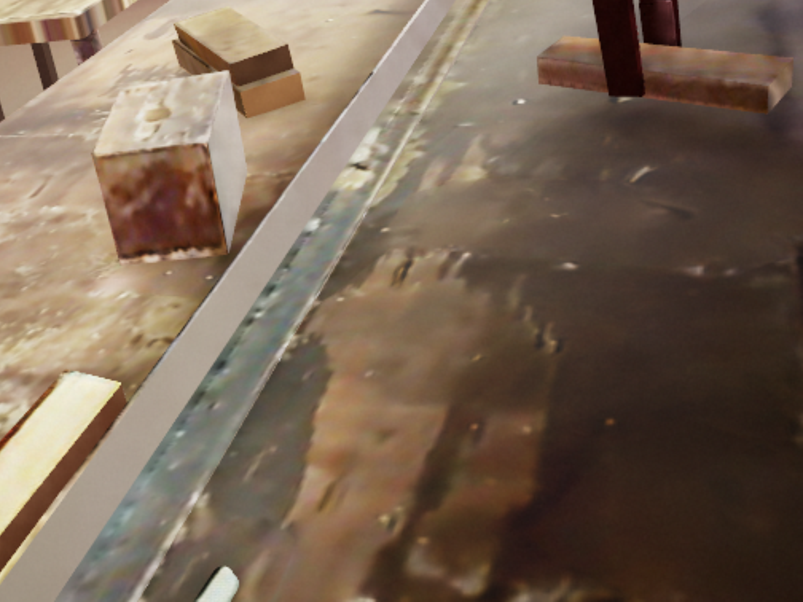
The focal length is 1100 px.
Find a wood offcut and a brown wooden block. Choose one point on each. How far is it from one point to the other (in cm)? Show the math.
Wood offcut: pixel (716, 72), depth ≈ 63.3 cm
Brown wooden block: pixel (180, 177), depth ≈ 61.0 cm
Gap across the image ≈ 31.3 cm
Depth gap = 63.3 - 61.0 = 2.3 cm
Total distance = √(gap across the image² + depth gap²) = √(31.3² + 2.3²) = 31.4 cm
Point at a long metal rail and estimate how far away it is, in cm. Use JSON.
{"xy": [125, 537], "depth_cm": 42.4}
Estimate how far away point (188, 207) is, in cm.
61.7
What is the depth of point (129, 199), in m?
0.619
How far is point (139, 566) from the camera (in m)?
0.408
